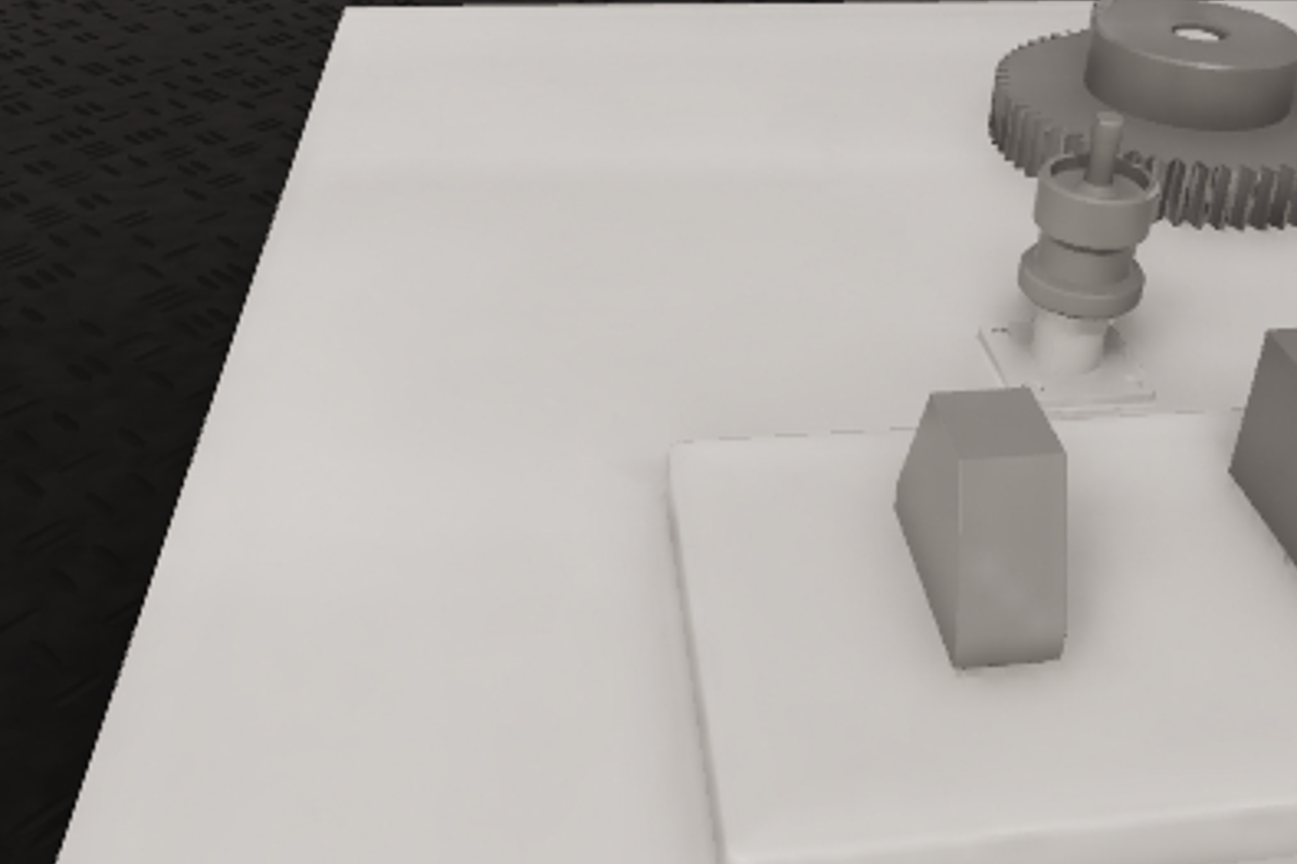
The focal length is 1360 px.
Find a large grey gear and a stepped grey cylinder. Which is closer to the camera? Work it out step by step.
Large grey gear: pixel (1255, 156), depth ≈ 20.2 cm
Stepped grey cylinder: pixel (1088, 208), depth ≈ 14.9 cm
Depths: 14.9 < 20.2
Answer: stepped grey cylinder
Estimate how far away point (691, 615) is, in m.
0.119
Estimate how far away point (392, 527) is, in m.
0.137
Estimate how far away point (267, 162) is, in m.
0.221
